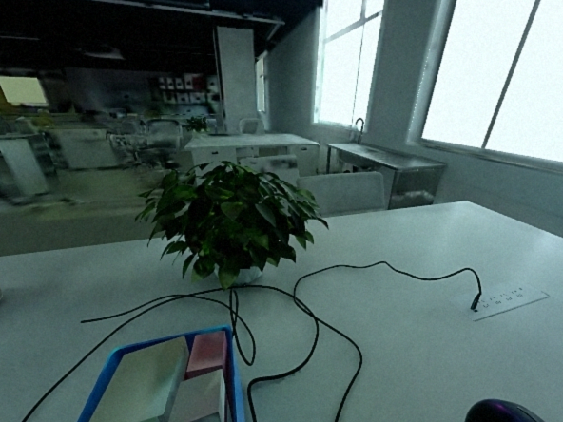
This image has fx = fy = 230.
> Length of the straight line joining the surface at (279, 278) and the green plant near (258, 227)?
241 mm.
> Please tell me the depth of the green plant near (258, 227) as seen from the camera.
487 mm.
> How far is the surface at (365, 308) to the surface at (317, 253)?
251 mm.
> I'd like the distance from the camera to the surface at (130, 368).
294 mm.
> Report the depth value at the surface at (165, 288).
630 mm.
